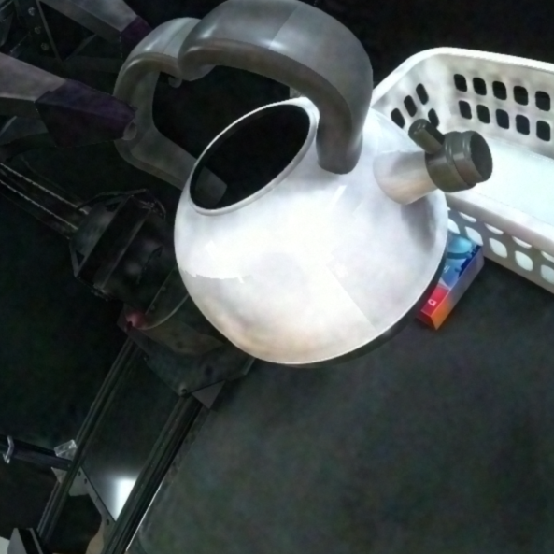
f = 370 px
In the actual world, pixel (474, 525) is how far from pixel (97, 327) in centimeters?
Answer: 52.3 centimeters
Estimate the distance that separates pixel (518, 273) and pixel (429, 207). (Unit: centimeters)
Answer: 21.7 centimeters
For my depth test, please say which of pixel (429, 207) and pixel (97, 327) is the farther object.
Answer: pixel (97, 327)
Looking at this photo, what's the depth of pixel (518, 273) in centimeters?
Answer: 27.2 centimeters
